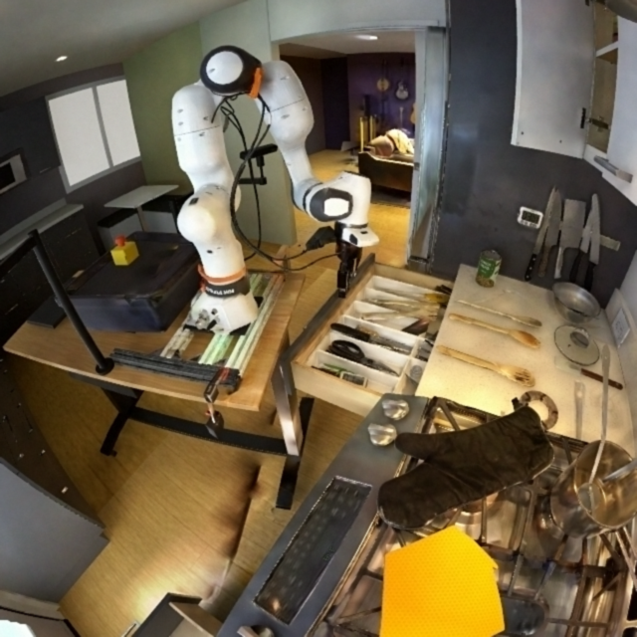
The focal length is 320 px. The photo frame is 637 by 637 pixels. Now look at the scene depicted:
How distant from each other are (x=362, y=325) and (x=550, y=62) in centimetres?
101.8

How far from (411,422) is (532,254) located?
78.1 cm

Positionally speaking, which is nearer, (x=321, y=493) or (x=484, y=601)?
(x=484, y=601)

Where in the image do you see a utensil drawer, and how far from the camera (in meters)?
[349,401], 0.856 meters

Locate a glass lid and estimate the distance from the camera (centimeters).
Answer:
(569, 336), 74.3 centimeters

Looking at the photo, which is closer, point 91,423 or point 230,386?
point 230,386

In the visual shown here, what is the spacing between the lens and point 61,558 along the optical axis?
2.620 feet

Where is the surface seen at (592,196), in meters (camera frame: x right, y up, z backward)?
(0.870, 0.387, -0.692)

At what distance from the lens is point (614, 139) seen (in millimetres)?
382

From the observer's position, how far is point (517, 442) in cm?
47.6

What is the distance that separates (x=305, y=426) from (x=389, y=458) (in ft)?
3.309

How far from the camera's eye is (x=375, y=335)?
1036 mm

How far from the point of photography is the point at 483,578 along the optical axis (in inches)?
10.35

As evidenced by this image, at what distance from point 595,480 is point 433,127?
1.090 metres

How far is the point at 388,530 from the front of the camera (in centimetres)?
48.4

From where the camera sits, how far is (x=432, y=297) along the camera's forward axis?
1134mm

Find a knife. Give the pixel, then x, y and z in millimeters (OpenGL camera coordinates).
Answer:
(343, 327), at (82, -30, -1024)

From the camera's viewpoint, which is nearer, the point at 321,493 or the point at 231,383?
the point at 321,493

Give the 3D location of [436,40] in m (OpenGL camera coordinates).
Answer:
(0.373, 0.879, -0.684)

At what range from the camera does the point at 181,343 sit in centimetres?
83.9
